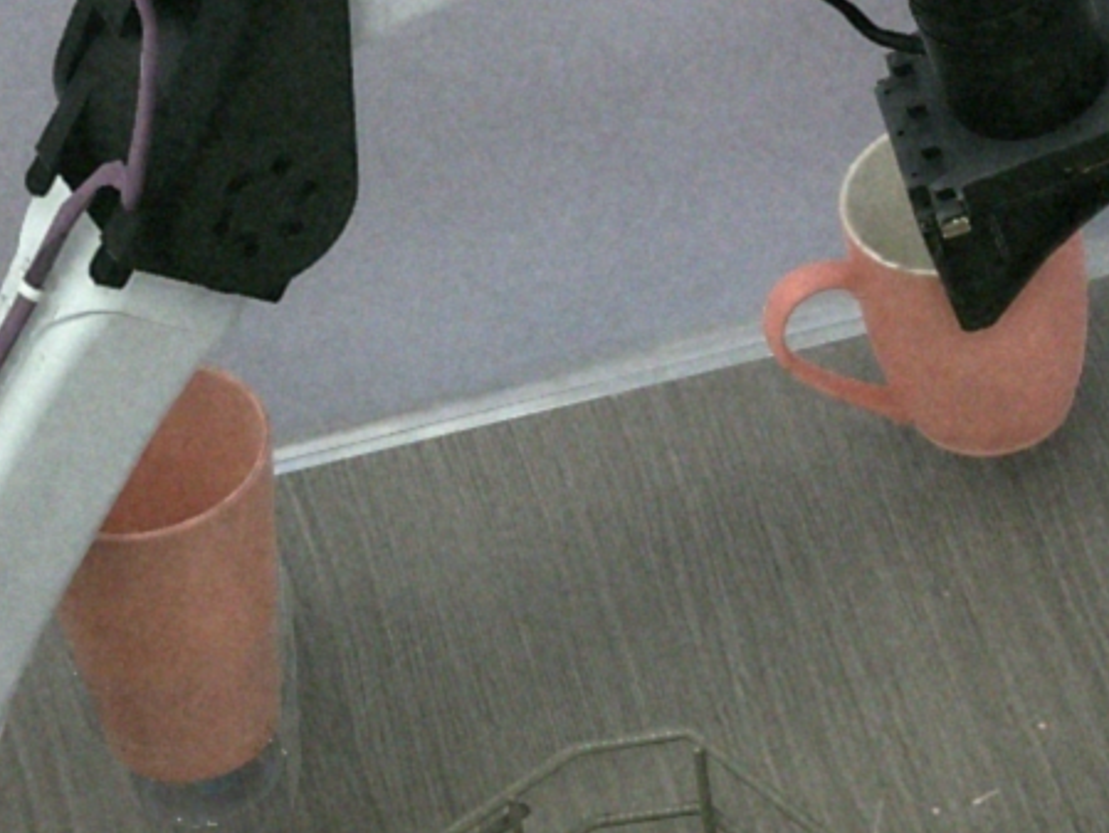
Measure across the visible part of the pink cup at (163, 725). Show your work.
Physical span ≈ 7.3 cm
Endpoints: (87, 743), (295, 695)
Apparent span = √((295 - 87)² + (743 - 695)²) = 213 px
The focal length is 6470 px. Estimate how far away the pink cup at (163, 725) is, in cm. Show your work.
Depth = focal length × physical span / apparent span = 6470 × 7.3 / 213 = 221.7 cm
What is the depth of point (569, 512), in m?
2.327
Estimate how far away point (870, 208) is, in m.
2.266
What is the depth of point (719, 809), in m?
2.207
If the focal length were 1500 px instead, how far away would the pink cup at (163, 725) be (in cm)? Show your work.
Depth = focal length × physical span / apparent span = 1500 × 7.3 / 213 = 51.4 cm
